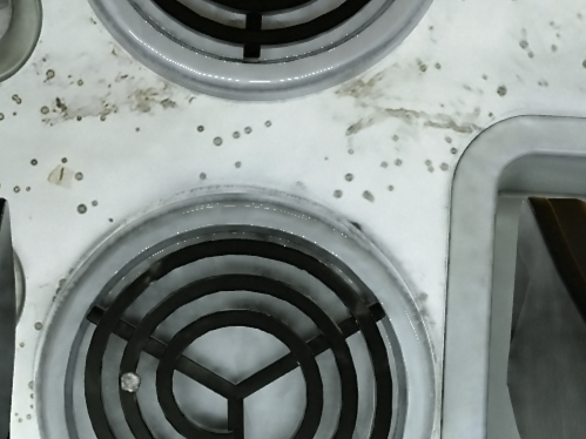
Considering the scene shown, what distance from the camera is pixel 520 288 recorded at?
0.148 metres

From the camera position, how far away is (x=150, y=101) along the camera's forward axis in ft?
1.623

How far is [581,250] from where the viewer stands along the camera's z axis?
0.134 meters

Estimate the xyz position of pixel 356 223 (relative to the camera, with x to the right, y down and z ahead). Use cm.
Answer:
(2.2, 0.1, 49.7)

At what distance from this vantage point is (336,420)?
1.590 ft

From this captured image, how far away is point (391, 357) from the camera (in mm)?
491

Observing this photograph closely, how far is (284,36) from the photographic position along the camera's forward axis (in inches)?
18.91

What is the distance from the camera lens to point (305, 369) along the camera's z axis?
0.476 m

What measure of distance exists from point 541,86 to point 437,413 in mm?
118

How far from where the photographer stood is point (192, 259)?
0.475 metres

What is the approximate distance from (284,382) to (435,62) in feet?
0.398

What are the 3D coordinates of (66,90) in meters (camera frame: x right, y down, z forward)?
(-0.078, -0.044, 0.493)

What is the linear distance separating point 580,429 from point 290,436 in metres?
0.369

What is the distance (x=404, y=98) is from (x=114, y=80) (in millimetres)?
100

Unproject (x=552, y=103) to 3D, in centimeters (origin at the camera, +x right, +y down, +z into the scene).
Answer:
(8.9, -4.0, 50.3)

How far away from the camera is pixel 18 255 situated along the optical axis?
1.607 ft

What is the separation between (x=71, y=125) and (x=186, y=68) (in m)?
0.045
